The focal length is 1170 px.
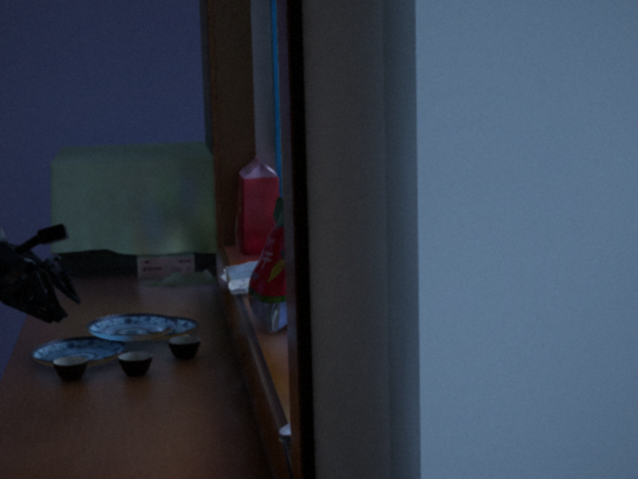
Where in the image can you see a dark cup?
(187, 345)

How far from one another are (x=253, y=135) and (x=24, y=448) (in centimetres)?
119.0

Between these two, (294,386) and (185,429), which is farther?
(185,429)

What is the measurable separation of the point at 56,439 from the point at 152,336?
1.584 ft

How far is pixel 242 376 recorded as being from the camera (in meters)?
2.068

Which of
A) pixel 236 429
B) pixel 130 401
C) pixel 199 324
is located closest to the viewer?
pixel 236 429

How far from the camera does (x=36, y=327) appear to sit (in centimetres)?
245.0

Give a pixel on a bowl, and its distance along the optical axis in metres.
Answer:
[76,366], 2.051 metres

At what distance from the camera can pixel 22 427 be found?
72.10 inches

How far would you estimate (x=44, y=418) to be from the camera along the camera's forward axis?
6.139 ft

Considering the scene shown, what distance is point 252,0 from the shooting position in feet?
8.838

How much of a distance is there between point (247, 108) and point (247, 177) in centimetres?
19.6

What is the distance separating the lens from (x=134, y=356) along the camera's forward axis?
2.120m

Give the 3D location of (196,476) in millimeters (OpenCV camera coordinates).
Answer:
(-168, 326, 1612)

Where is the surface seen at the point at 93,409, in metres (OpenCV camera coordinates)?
(-0.368, 0.277, 1.909)

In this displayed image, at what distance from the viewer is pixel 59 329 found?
2429 mm

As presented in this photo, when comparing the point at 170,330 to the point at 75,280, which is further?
the point at 75,280

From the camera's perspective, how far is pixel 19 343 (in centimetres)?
232.8

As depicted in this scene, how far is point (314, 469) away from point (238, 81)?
1577 millimetres
